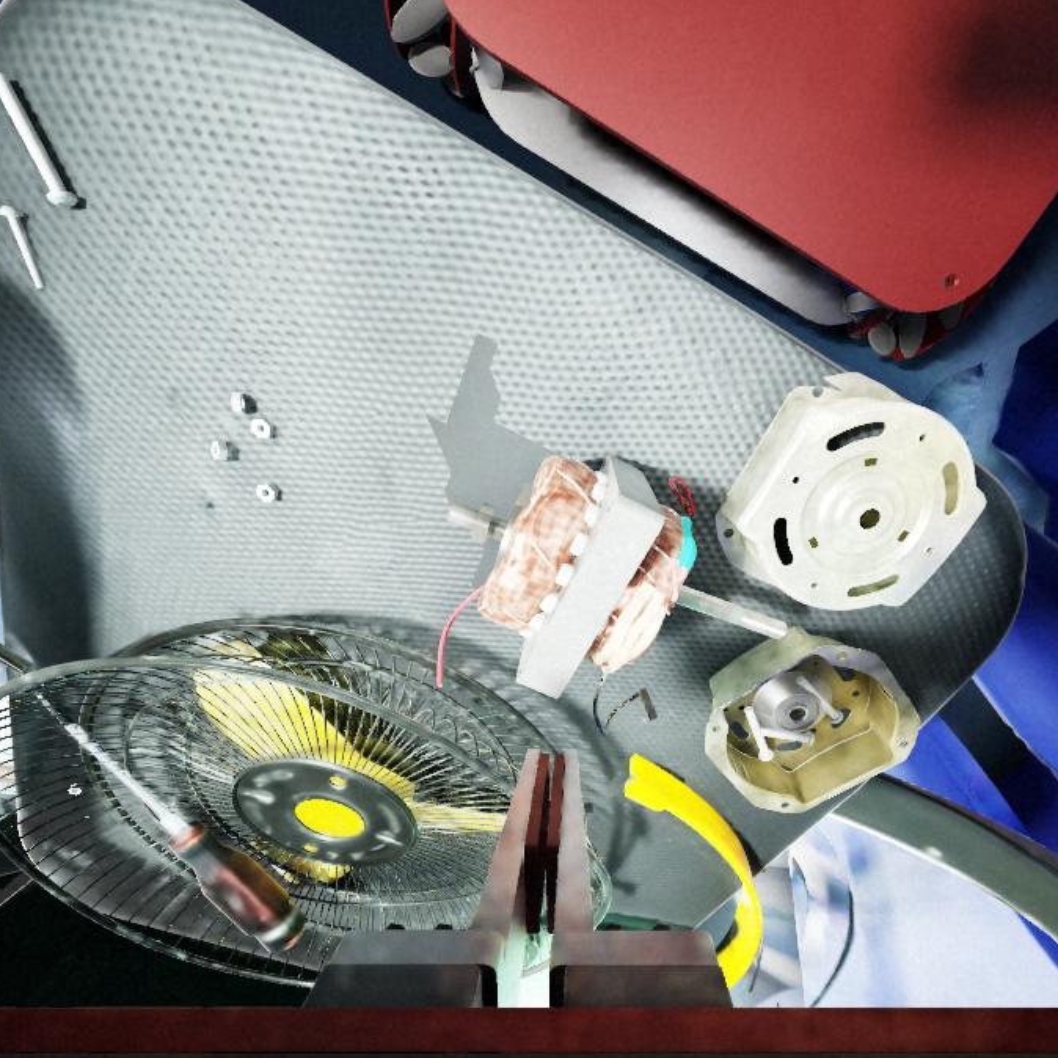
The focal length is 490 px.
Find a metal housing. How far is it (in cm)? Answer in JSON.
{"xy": [779, 702], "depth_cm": 26.6}
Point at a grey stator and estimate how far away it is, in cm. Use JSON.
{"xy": [611, 548], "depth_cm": 15.7}
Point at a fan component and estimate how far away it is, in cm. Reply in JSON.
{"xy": [383, 810], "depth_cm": 27.6}
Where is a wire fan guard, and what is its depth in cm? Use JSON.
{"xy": [344, 636], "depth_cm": 20.8}
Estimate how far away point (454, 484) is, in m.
0.227
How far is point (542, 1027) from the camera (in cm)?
6.2
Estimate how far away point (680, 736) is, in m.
0.290
